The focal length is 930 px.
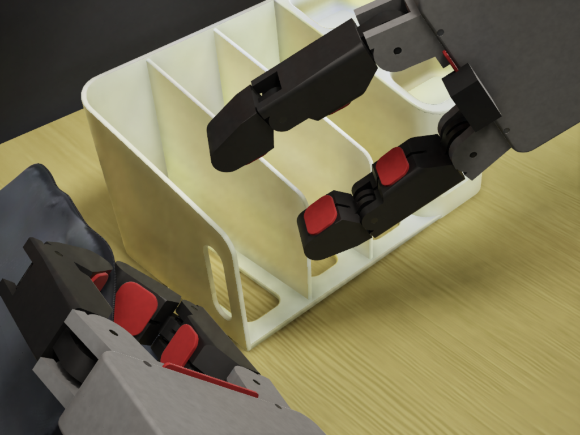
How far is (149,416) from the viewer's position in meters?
0.432

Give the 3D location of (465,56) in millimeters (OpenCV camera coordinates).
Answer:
(125, -114, 659)

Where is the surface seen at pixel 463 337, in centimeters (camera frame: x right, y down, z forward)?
(16.3, 11.3, 87.1)

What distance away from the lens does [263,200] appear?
89.1 cm

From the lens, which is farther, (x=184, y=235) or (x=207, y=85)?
(x=207, y=85)

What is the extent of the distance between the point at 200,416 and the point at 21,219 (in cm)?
34.6

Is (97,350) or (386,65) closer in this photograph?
(97,350)

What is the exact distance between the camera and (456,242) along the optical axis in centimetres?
98.1

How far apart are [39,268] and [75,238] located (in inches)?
5.00

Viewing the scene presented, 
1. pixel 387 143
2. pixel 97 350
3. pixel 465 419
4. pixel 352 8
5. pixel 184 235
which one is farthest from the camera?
pixel 352 8

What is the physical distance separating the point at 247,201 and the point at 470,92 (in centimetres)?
32.1

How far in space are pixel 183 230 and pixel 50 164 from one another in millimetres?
359

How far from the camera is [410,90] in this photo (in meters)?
0.993

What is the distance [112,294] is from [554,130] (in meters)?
0.356

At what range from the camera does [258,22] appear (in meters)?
1.019

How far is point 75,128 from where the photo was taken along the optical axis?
1.202 metres

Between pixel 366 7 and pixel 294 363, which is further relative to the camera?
pixel 294 363

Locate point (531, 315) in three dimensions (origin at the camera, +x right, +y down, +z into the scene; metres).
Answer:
(0.231, 0.094, 0.889)

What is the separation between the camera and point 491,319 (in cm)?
88.8

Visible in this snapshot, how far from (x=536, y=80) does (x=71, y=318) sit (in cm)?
38.1

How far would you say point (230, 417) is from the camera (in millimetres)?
499

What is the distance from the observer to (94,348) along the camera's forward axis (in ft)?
1.614

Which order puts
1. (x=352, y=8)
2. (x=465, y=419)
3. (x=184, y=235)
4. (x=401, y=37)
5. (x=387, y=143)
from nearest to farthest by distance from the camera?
(x=401, y=37) → (x=465, y=419) → (x=184, y=235) → (x=387, y=143) → (x=352, y=8)
